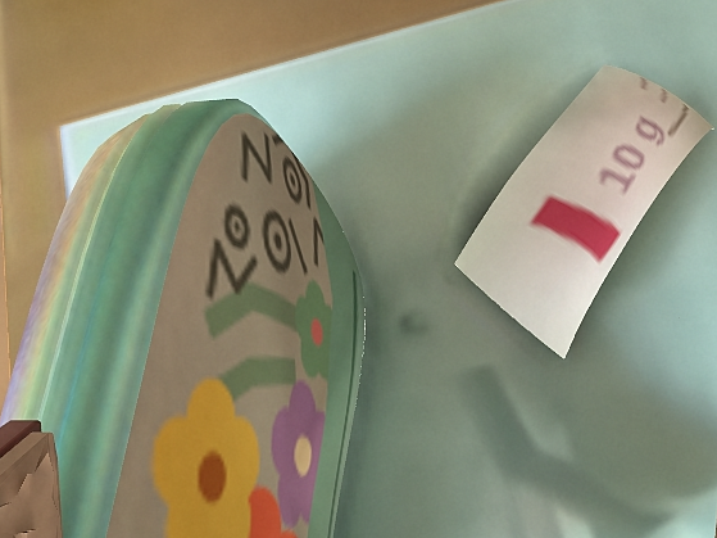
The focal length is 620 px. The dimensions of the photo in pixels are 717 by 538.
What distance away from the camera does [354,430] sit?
23.9cm

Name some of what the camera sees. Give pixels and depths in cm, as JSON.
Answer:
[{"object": "white sachet", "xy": [563, 244], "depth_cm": 22.3}]

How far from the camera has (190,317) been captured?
134mm

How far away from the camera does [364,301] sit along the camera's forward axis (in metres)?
0.251

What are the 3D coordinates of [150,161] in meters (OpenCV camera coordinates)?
(-0.048, -0.025, 0.143)

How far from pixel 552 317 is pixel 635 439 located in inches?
2.10

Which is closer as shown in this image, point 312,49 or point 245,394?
point 245,394

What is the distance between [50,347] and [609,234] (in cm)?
18.0

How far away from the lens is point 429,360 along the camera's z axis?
9.57 inches

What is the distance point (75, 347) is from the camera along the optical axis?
12.8 centimetres

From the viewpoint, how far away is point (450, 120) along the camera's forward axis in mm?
269

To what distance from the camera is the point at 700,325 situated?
0.237 metres

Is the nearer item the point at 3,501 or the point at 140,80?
the point at 3,501

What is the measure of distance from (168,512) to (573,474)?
0.518 ft

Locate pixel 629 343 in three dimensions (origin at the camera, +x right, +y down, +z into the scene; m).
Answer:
(0.105, 0.029, 0.238)

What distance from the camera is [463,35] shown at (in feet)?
0.916

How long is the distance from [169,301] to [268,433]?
48mm

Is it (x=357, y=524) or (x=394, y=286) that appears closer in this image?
(x=357, y=524)
